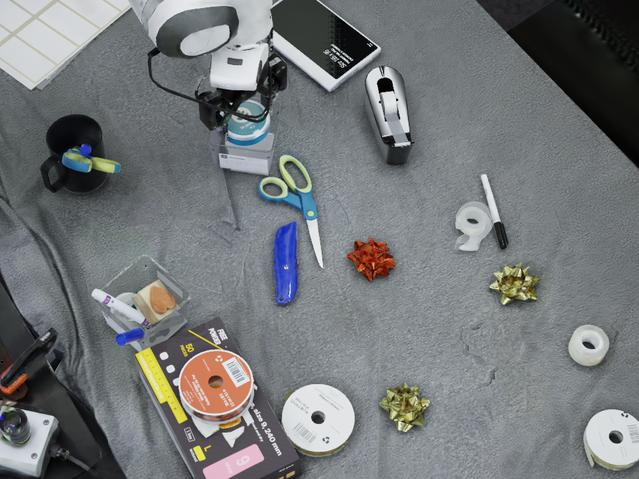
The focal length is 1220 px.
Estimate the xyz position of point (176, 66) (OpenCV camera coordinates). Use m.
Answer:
(-0.236, -0.287, 2.010)

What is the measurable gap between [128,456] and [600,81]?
122.0 cm

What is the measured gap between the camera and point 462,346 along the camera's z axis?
175.3 cm

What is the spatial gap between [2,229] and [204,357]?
0.400m

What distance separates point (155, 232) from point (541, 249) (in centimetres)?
58.4

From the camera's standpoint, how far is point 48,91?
1.975 meters

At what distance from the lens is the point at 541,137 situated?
1956mm

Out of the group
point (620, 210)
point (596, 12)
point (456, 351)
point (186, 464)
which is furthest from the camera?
point (596, 12)

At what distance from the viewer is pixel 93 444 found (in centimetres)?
165.5

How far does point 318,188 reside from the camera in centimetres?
189.0

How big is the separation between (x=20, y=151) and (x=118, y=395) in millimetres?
451

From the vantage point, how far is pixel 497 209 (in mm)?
1879

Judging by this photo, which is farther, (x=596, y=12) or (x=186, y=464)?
(x=596, y=12)

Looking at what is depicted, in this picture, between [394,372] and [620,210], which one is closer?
[394,372]

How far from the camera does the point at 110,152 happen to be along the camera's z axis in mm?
1915

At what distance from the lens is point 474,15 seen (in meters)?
2.090

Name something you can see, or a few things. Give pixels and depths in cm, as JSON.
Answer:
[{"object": "gold gift bow", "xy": [523, 286], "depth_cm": 179.7}, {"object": "white ribbon spool", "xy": [330, 409], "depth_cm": 167.1}]

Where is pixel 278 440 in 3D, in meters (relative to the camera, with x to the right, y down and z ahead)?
(-0.054, 0.266, 1.607)
